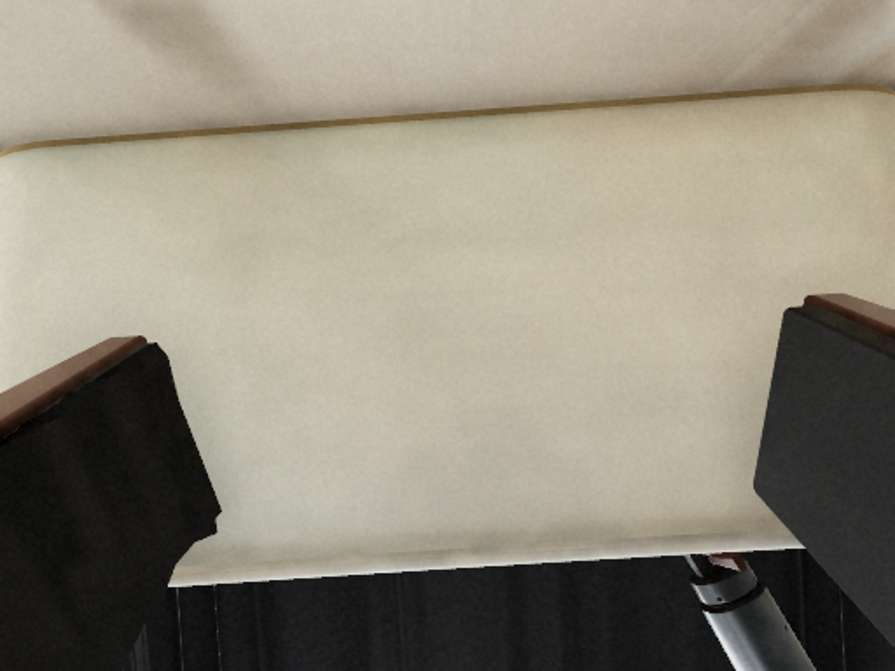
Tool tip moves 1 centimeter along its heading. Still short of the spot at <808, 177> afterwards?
yes

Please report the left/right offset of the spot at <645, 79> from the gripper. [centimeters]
2.8 centimeters right, more or less.

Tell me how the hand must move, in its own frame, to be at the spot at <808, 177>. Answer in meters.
Go 0.058 meters right, 0.027 meters up and 0.035 meters forward.

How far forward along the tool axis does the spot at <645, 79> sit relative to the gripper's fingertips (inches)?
Approx. 1.4 inches.

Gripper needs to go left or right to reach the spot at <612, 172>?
I'd say right.

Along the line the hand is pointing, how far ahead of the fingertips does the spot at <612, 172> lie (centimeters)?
I'd say 3.6 centimeters.

